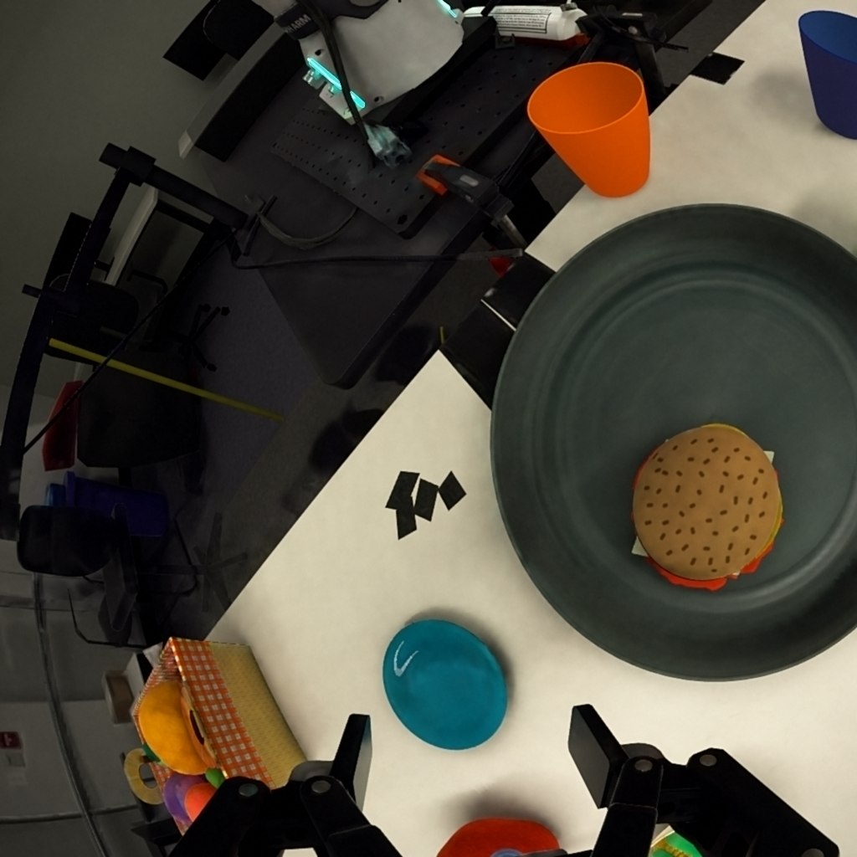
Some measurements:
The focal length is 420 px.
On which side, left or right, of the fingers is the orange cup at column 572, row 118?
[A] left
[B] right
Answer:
B
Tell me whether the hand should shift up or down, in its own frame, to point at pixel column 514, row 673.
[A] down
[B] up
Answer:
A
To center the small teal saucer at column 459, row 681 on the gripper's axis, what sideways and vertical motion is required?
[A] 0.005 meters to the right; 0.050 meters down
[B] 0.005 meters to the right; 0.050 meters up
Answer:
A
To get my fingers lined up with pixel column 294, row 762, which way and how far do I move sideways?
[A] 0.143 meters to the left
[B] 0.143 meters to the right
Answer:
A
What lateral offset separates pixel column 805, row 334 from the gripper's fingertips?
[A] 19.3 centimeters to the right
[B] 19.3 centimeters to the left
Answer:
A
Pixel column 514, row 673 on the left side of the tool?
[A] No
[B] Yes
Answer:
A
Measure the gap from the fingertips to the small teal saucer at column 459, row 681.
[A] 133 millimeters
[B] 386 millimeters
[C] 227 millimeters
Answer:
A
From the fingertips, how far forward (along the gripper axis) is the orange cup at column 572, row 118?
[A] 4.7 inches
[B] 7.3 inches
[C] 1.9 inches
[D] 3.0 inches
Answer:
D
